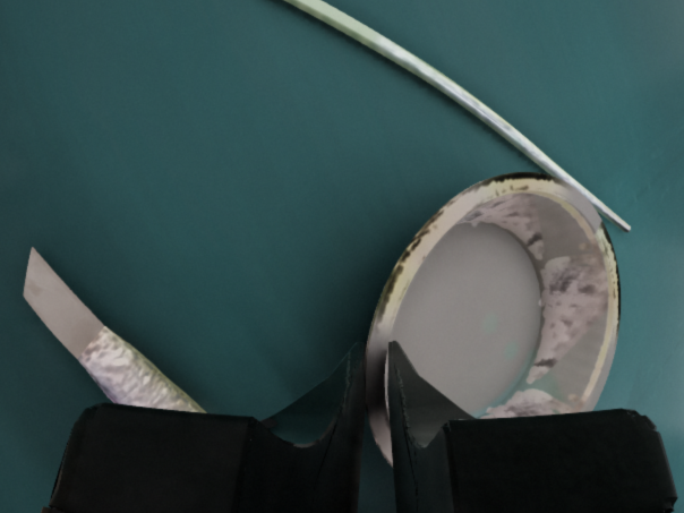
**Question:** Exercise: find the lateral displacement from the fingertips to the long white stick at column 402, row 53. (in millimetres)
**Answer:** Right 11 mm.

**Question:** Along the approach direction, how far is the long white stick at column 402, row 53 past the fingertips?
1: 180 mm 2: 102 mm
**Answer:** 2

